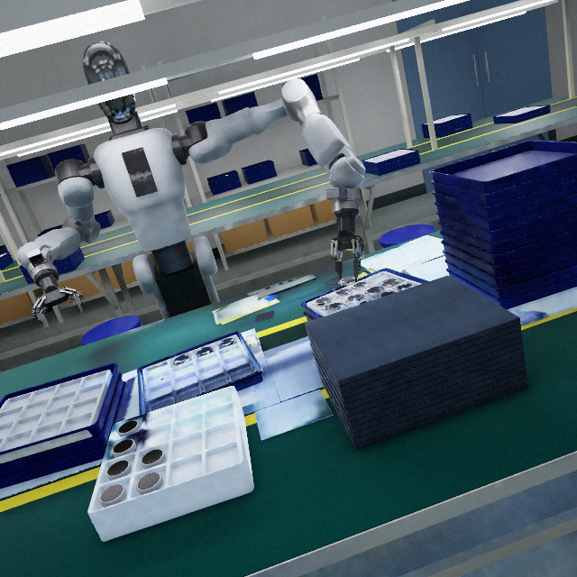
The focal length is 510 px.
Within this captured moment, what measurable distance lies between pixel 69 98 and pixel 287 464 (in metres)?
1.123

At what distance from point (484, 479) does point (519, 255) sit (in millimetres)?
579

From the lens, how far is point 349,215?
1420 mm

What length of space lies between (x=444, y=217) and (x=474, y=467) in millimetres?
735

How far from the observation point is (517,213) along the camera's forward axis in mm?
1118

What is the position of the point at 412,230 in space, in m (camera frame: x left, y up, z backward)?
(-0.704, 0.330, -2.923)

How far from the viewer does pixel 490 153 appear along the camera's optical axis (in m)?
1.364

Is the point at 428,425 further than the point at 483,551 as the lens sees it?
No

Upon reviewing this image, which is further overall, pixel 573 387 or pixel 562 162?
pixel 562 162

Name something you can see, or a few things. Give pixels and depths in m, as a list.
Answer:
- pale blue sheet (269, 418): 1.051 m
- white compartment tray (159, 459): 0.916 m
- white paper (243, 306): 1.691 m

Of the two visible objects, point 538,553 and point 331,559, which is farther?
point 538,553

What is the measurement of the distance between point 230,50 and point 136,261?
0.753 m

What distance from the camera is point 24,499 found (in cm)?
101.9

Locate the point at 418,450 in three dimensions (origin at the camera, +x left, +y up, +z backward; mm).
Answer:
(-216, -268, -853)

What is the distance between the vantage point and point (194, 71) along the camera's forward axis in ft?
4.952

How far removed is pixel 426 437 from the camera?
0.876 meters

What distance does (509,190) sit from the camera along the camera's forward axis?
1.105 m

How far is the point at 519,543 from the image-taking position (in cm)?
130.4
